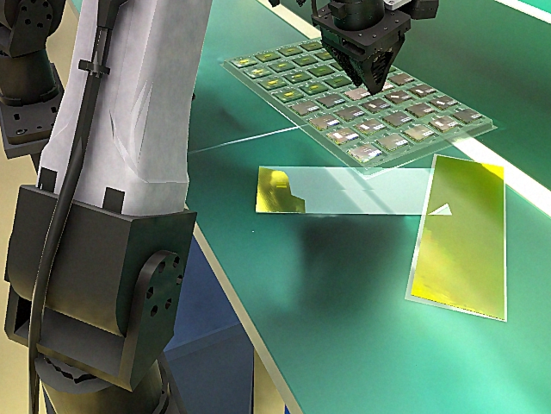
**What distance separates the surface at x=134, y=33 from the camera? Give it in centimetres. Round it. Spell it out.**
twenty-five centimetres

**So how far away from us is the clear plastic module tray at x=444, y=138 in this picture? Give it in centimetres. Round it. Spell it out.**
sixty-one centimetres

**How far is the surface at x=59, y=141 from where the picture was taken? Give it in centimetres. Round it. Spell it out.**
twenty-six centimetres

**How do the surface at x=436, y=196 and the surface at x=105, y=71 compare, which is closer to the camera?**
the surface at x=105, y=71

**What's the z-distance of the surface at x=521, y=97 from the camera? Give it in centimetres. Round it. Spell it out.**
seventy-two centimetres

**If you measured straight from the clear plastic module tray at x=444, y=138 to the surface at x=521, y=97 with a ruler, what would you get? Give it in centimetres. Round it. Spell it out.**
nineteen centimetres

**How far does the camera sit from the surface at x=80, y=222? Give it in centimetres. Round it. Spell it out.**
twenty-five centimetres

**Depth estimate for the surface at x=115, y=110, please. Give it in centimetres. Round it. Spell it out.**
twenty-five centimetres

